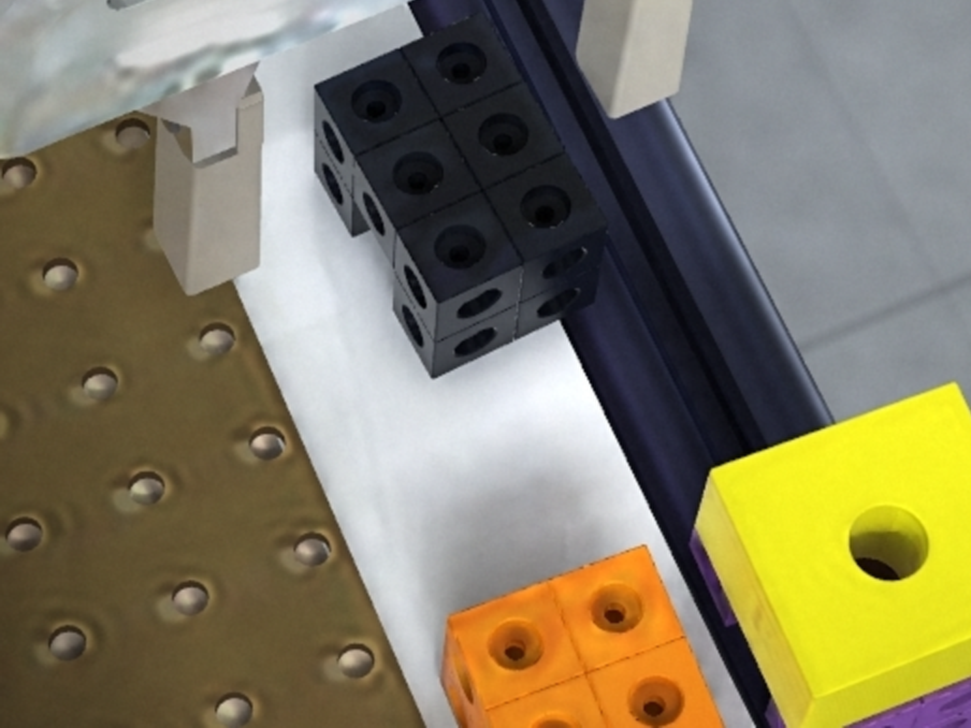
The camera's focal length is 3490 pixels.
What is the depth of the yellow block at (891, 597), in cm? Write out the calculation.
Actual size ~ 5.5 cm
Edge pixels: (825, 428), (929, 692)
Size in the image = sqrt((929 - 825)**2 + (692 - 428)**2) = 284 px
Distance = focal length * actual size / size in the image = 3490 * 5.5 / 284 = 67.6 cm
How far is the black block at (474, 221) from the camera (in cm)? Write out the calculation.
Actual size ~ 6.7 cm
Edge pixels: (381, 55), (536, 330)
Size in the image = sqrt((536 - 381)**2 + (330 - 55)**2) = 316 px
Distance = focal length * actual size / size in the image = 3490 * 6.7 / 316 = 74.0 cm
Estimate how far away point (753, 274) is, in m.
0.76
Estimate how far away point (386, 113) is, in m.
0.72
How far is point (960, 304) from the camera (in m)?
1.86
